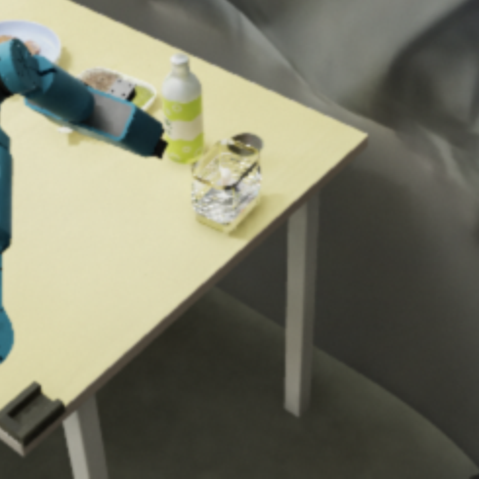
> Compared to 0.08 m, is the silver wire utensil holder at (204,214) wider?
Yes.
> Length of the silver wire utensil holder at (204,214)? Tell me briefly.
It comes to about 0.15 m.
> Camera-to-green soda bottle at (184,110) range? Tell me briefly.
About 1.76 m.
